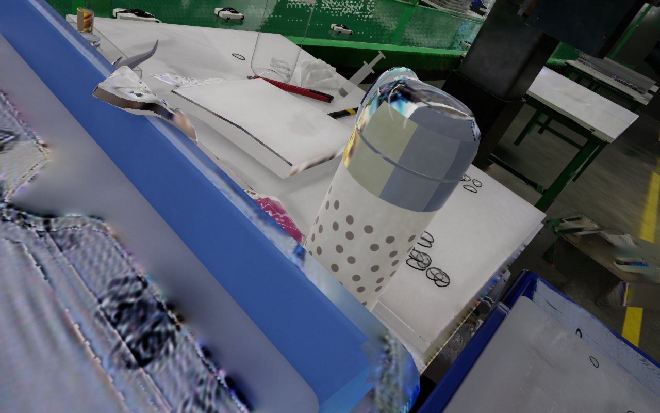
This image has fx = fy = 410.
**Question:** In this picture, how far from the camera is the white cloth located at (324, 76) in cm?
**Answer:** Approx. 67.2 centimeters.

**Question:** Is the syringe located at (356, 76) further back in the scene than the spot at pixel (359, 118)? Answer yes or no.
**Answer:** Yes.

**Question:** Tell me the distance from the viewpoint to the spot at pixel (324, 123). [cm]
**Answer:** Approx. 48.1 centimeters.

**Question:** Please tell me the depth of the white rectangular slab located at (244, 113) as seen from the camera. [cm]
**Answer:** Approx. 42.5 centimeters.

**Question:** Determine whether the spot at pixel (155, 110) is located at a distance greater than 40 centimeters from the camera. Answer yes or no.
**Answer:** No.

**Question:** Depth check: is the spot at pixel (232, 371) in front of the spot at pixel (62, 34) from the camera's point of view? Answer yes or no.
**Answer:** Yes.

